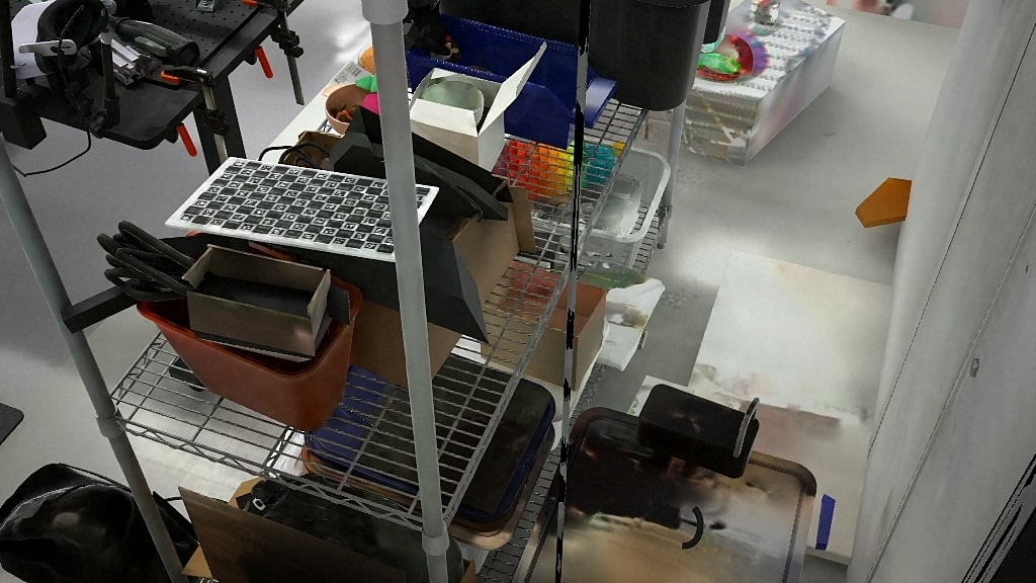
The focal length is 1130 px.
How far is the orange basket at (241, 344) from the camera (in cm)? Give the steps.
Physical size ≈ 33.3 cm
Edge pixels: (107, 261), (347, 364)
Size in pixels = sqrt((347 - 107)^2 + (364 - 261)^2) = 261 px
Depth = focal length * physical size / size in pixels = 1130 * 33.3 / 261 = 144.2 cm
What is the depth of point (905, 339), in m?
2.213
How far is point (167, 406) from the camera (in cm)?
252.4
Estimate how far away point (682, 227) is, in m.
2.919
